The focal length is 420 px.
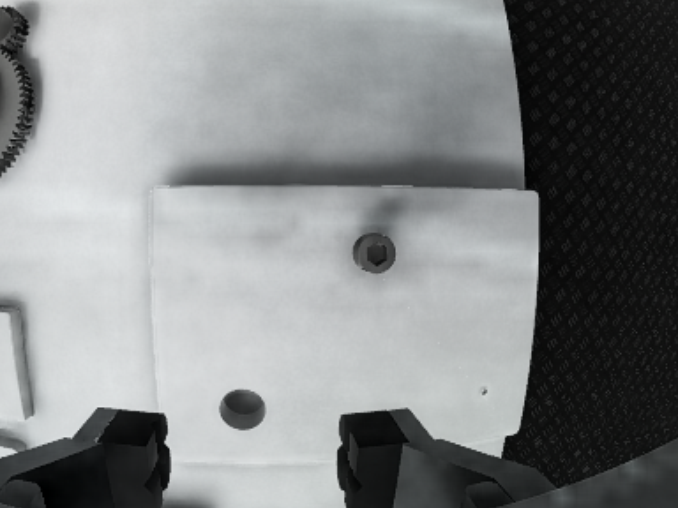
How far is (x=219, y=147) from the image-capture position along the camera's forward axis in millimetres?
149

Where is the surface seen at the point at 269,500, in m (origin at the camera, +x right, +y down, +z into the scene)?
(-0.027, 0.109, 0.163)

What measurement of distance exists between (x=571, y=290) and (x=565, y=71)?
11.0cm

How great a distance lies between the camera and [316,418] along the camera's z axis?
0.150 m

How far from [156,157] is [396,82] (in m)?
0.099

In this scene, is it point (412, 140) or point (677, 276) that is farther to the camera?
point (677, 276)

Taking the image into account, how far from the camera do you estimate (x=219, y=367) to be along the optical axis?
14.2cm

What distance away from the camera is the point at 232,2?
0.476 ft

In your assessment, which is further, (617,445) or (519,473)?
(617,445)

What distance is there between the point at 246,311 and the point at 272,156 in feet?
0.190

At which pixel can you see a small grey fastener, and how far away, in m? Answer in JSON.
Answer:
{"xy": [369, 254], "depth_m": 0.138}

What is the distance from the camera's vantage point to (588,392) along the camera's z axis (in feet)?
0.654

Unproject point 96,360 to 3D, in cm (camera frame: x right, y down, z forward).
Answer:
(-9.5, 4.4, 14.5)

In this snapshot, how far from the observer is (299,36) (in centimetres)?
15.1

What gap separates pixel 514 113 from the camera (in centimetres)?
17.1

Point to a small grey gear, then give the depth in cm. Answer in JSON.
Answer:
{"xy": [13, 30], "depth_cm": 11.8}

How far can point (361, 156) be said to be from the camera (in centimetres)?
15.9

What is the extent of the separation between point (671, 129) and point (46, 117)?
337 millimetres

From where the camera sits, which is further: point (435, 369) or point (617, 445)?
point (617, 445)
